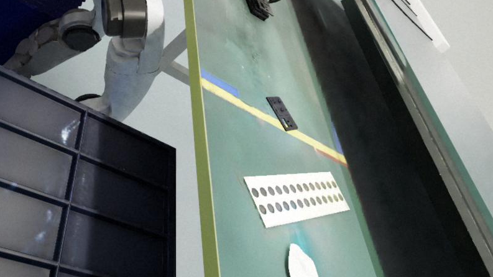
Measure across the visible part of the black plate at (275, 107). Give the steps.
Real span ≈ 7.4 cm
Edge pixels: (272, 96), (292, 130)
Apparent span = √((292 − 272)² + (130 − 96)²) = 39 px
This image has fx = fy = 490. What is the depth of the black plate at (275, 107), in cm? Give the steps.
Distance = focal length × real span ÷ apparent span = 490 × 7.4 ÷ 39 = 93.0 cm
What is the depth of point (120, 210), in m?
0.766
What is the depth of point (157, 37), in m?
0.950
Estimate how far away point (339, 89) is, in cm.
126.9
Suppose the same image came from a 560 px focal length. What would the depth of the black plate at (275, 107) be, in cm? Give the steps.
Distance = focal length × real span ÷ apparent span = 560 × 7.4 ÷ 39 = 106.3 cm
